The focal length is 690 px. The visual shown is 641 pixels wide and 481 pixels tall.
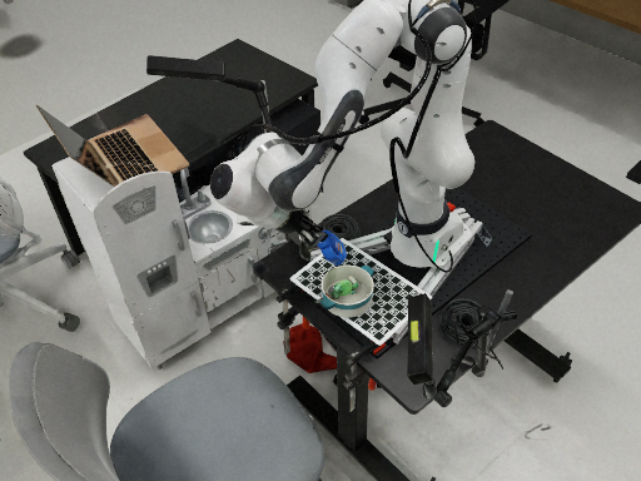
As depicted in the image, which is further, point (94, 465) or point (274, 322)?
point (274, 322)

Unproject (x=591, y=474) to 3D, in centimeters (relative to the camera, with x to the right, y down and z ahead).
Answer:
(88.1, 75.9, 225.4)

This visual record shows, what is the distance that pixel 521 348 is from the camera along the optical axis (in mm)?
2482

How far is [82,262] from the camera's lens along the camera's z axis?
9.771 ft

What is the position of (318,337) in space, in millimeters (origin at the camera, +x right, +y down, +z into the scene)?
(-7, 368, 2631)

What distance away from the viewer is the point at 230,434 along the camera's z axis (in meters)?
1.788

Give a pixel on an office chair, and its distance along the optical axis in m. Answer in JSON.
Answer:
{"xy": [8, 201], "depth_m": 2.461}

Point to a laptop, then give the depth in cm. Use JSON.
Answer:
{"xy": [154, 148], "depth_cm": 213.5}

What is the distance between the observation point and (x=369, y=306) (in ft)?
5.578

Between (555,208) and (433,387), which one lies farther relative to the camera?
(555,208)

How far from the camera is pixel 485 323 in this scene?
1447 millimetres

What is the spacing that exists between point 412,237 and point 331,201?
1.492m

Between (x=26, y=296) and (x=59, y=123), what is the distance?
887 millimetres

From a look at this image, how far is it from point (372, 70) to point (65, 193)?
49.15 inches

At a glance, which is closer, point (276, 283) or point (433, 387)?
point (433, 387)

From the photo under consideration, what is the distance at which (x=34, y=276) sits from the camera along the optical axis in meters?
2.931

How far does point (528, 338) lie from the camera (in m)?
2.512

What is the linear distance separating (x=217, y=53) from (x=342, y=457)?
1.805m

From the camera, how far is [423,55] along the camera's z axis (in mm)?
1292
